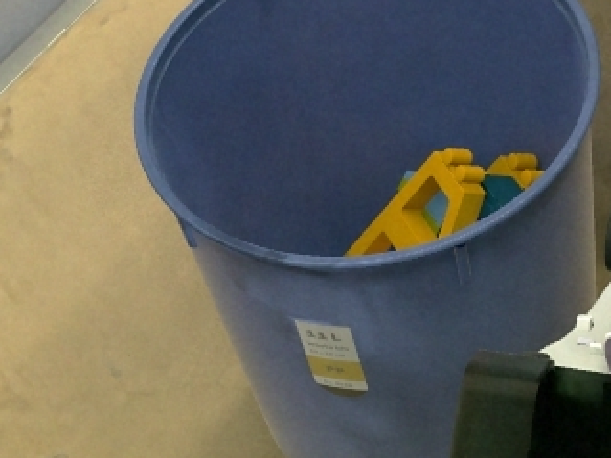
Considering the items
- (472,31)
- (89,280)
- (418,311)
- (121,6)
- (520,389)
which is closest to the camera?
(520,389)

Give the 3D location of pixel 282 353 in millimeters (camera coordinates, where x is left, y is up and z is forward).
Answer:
(12, -66, 1321)

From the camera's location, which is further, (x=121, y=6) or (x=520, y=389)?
(x=121, y=6)

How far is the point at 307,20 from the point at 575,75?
6.53 inches

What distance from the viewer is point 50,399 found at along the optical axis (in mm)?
1553

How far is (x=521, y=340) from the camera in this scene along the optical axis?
1.319 m

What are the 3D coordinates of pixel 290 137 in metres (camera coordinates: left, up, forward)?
(0.009, 0.054, 1.459)

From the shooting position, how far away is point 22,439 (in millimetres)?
1536

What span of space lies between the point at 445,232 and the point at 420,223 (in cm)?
3.9

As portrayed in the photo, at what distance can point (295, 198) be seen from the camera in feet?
4.885

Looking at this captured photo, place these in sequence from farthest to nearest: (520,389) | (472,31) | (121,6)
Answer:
(121,6), (472,31), (520,389)

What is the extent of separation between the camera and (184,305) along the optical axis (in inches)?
62.36

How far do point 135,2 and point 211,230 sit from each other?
55.6cm

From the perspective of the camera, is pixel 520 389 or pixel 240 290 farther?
pixel 240 290

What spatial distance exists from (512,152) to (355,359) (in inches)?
8.70

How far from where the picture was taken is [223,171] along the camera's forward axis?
56.03 inches

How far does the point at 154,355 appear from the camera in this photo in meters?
1.562

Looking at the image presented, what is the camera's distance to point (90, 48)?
1.752 meters

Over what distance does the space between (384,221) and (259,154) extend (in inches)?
3.26

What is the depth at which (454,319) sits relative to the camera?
4.185 feet

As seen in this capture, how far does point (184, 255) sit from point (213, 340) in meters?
0.075

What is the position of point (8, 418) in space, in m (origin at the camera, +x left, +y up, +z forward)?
(0.185, -0.118, 1.549)
